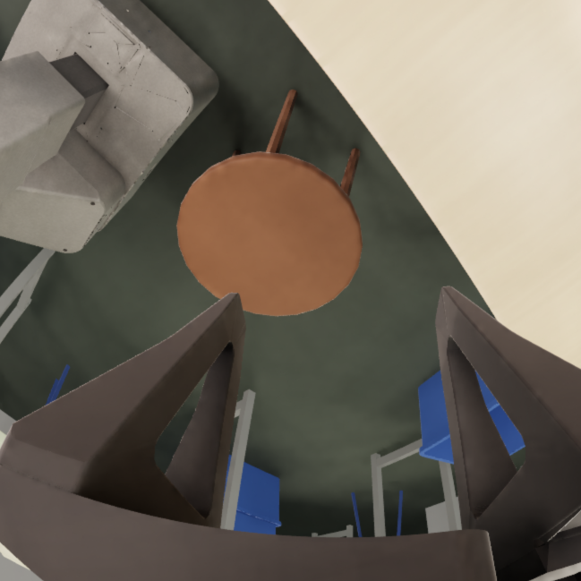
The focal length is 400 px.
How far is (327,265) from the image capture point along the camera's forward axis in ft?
2.240

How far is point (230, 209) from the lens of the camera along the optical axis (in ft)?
2.074

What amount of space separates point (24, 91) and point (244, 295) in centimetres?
54.8

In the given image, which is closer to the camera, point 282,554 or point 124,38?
point 282,554

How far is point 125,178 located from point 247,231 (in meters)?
0.414

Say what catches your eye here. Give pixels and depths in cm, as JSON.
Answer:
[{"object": "stool", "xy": [286, 267], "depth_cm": 69.3}]

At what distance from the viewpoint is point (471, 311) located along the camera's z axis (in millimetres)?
86

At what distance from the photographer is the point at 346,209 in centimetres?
61.0

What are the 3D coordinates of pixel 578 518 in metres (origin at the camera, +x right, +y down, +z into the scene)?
(0.040, 0.037, 0.042)

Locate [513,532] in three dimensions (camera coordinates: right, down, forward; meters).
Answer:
(0.038, 0.046, 0.055)

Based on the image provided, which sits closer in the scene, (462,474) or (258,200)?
(462,474)

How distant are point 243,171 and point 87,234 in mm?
487

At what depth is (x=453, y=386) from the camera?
0.310 ft

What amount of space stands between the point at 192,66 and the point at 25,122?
0.421 meters

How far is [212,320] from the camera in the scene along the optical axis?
9.5 centimetres

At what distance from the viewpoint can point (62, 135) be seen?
0.648 meters

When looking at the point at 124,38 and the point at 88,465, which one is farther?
the point at 124,38

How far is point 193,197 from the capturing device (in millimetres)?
628
